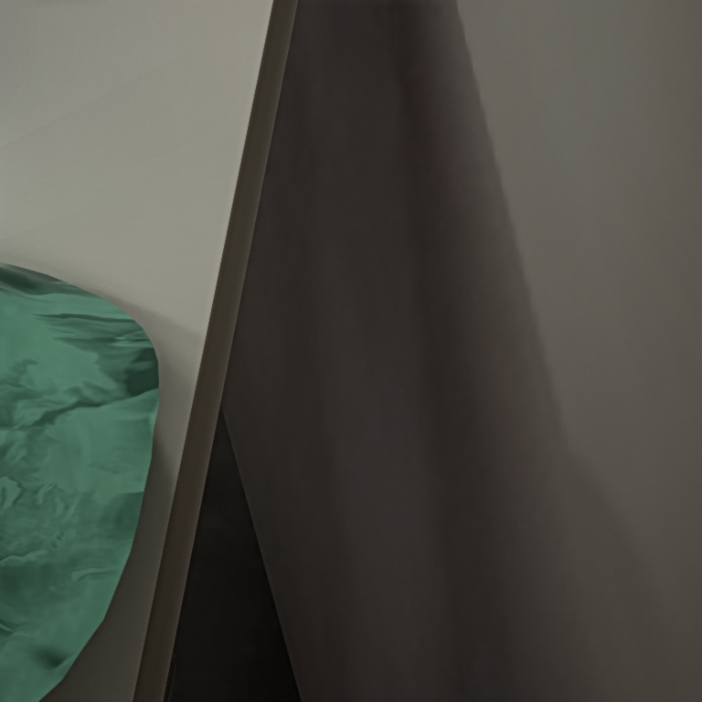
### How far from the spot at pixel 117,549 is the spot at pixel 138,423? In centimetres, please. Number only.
5.6

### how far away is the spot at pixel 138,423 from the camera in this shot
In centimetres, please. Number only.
81.9

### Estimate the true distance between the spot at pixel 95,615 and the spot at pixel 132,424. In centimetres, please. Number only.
8.1

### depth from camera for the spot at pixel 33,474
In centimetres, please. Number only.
79.3

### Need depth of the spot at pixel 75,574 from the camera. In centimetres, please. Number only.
76.8

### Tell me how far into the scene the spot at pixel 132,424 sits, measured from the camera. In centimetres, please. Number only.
81.8

